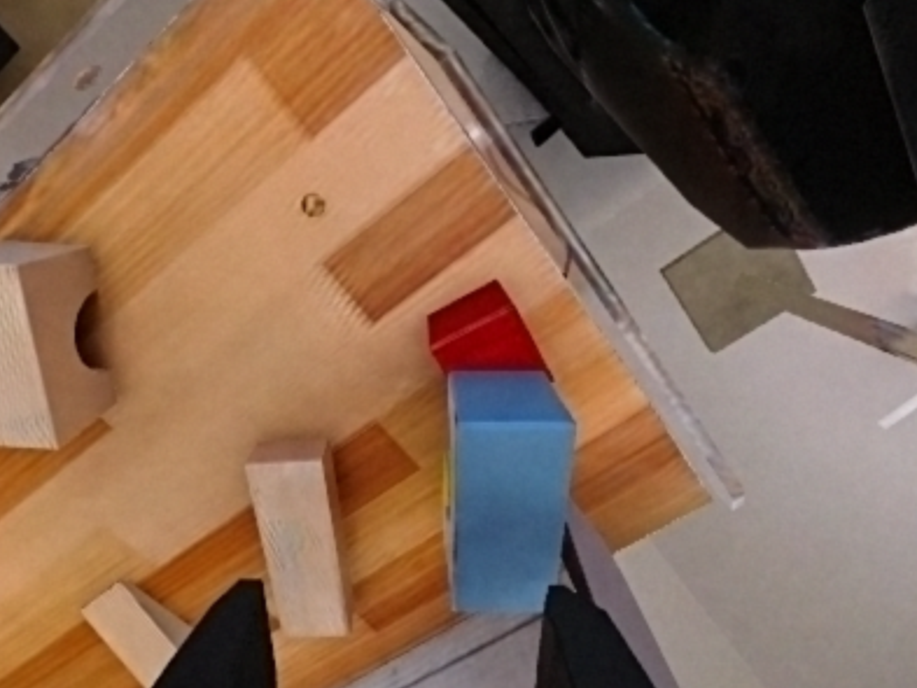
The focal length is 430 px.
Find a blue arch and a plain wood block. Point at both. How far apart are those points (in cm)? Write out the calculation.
Blue arch: at (516, 514), depth ≈ 11.1 cm
Plain wood block: at (309, 598), depth ≈ 17.9 cm
Gap in the image plane ≈ 9.7 cm
Depth gap = 17.9 − 11.1 = 6.8 cm
Distance = √(gap in the image plane² + depth gap²) = √(9.7² + 6.8²) = 11.8 cm
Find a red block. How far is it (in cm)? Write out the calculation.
Location: (484, 332)
Edge pixels: (443, 373), (526, 329)
Span in pixels = √((526 − 443)² + (373 − 329)²) = 94 px
True span ≈ 2.8 cm
Depth = focal length × true span / span in pixels = 430 × 2.8 / 94 = 12.8 cm
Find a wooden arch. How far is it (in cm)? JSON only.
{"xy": [33, 392], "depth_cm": 13.3}
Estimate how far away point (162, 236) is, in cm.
14.8
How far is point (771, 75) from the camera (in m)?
0.21
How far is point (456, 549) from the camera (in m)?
0.11
